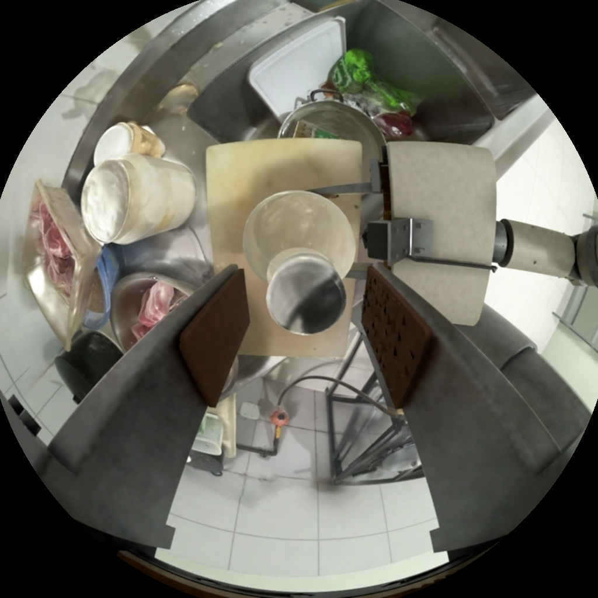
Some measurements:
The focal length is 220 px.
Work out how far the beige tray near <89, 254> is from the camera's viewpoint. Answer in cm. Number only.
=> 19.0
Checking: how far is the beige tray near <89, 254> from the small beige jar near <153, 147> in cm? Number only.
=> 19.3
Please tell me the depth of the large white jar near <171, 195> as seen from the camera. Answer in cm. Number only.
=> 21.9
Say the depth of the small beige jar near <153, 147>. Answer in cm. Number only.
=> 23.0
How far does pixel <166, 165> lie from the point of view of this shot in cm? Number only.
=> 20.8
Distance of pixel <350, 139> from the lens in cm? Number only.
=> 40.5
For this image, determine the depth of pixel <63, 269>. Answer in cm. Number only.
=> 19.2
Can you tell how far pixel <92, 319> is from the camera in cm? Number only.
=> 31.1
